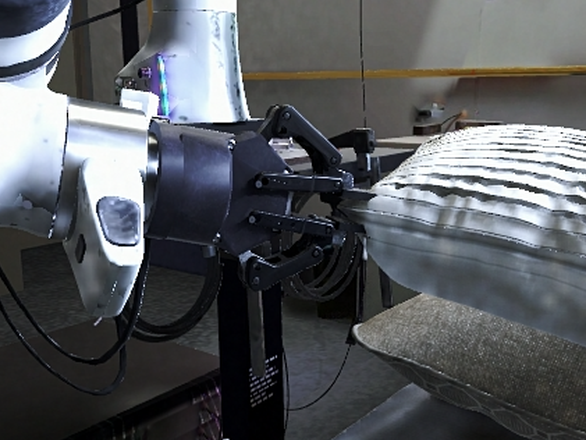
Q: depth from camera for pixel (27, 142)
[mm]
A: 390
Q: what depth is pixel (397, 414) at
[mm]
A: 913
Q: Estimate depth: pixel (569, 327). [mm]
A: 494
